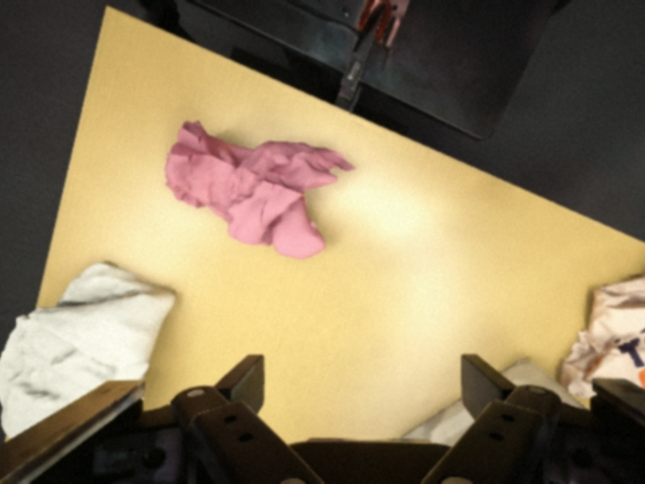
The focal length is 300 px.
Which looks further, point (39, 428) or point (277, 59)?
point (277, 59)

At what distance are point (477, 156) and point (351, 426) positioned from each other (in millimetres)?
997

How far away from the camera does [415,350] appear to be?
0.420m

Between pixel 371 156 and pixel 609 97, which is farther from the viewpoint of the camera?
pixel 609 97

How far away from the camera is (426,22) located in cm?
33.8

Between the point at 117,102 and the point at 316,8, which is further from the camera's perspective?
the point at 117,102

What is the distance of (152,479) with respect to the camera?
0.086m

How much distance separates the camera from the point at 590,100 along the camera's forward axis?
100.0cm

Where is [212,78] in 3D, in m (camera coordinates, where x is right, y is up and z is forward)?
(-0.122, 0.186, 0.364)

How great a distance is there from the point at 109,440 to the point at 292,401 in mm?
400

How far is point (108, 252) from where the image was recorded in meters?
0.409

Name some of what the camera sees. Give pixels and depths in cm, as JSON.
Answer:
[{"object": "pink cloth", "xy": [208, 174], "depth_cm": 33.3}]

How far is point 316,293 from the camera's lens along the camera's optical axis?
409 millimetres

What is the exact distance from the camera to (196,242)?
0.402 metres

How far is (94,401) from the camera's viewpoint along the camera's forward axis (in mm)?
83

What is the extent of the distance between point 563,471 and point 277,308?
1.192 ft

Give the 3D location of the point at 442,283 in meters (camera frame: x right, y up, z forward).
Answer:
(0.165, -0.056, 0.399)

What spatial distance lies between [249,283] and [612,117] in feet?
4.600
